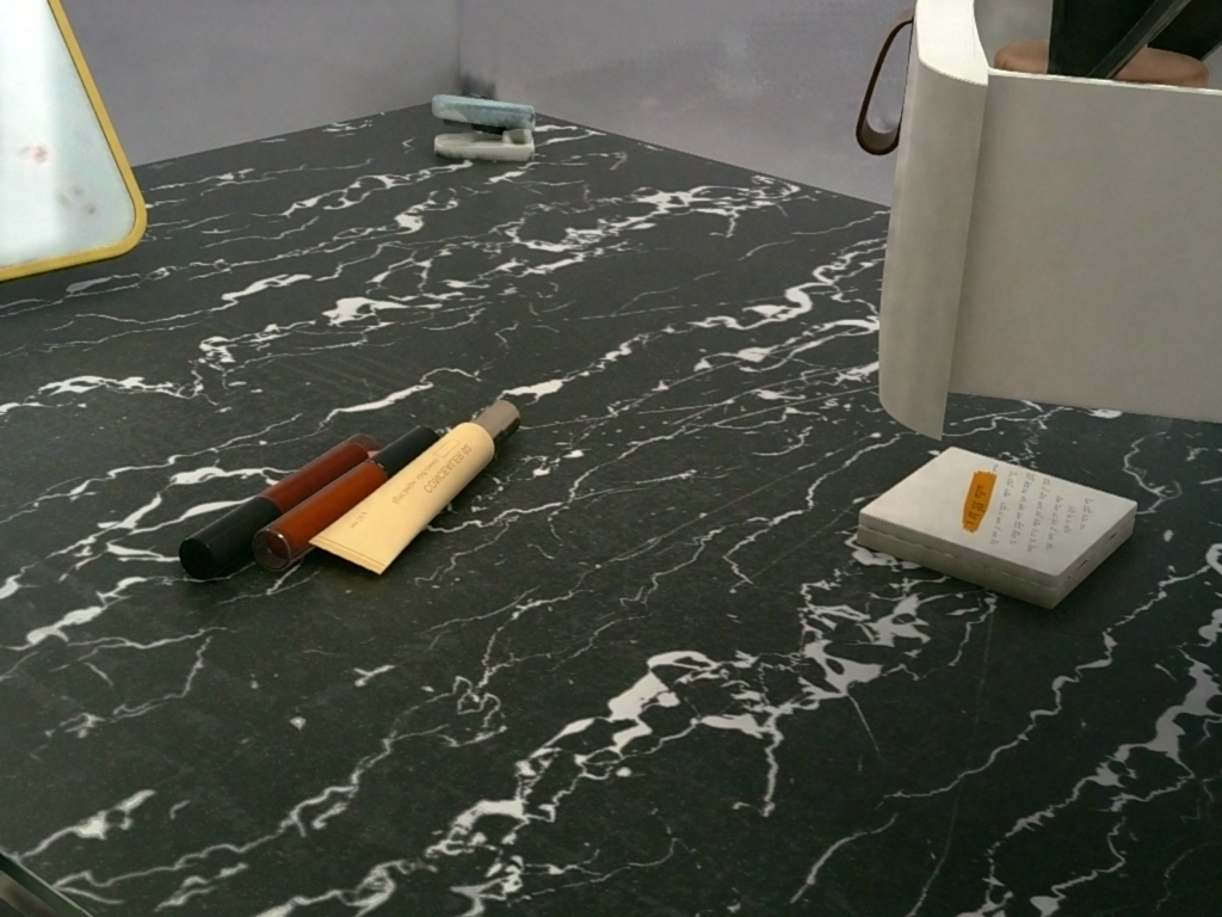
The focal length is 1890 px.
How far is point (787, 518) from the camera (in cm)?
71.0
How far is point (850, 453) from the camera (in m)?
0.769
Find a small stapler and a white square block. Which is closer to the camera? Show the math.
Small stapler: pixel (474, 114), depth: about 112.6 cm
White square block: pixel (1012, 515), depth: about 69.2 cm
Comparison: 69.2 < 112.6
Answer: white square block
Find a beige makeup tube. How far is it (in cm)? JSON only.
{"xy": [381, 511], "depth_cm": 67.1}
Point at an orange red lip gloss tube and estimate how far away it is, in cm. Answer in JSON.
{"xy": [294, 527], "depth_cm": 64.9}
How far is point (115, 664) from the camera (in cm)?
59.0
